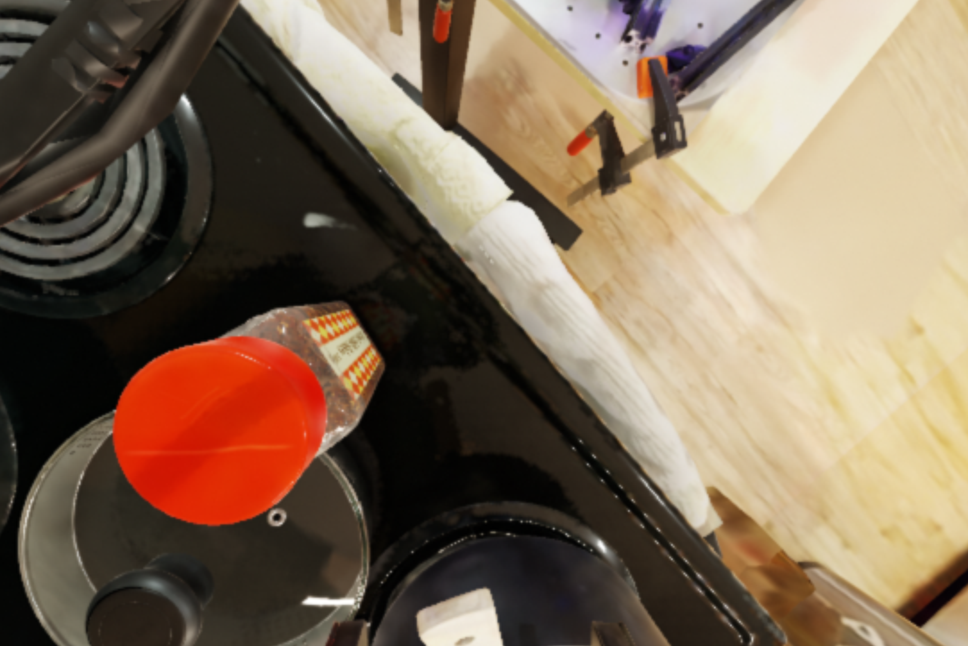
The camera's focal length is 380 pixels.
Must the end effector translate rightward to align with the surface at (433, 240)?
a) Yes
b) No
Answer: b)
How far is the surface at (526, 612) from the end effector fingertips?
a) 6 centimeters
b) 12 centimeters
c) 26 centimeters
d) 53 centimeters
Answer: b)
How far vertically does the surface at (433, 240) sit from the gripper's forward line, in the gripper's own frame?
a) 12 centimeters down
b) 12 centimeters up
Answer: b)
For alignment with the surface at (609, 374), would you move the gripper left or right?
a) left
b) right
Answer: b)
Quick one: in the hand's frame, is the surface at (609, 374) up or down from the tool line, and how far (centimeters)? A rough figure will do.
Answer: 2 centimeters up
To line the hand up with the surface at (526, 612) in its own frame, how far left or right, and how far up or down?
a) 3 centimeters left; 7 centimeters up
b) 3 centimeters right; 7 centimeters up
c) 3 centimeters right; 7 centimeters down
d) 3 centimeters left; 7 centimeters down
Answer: c)
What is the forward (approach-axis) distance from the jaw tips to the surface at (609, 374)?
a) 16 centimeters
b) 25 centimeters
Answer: b)
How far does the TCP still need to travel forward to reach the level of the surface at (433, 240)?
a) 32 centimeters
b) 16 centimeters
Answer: b)
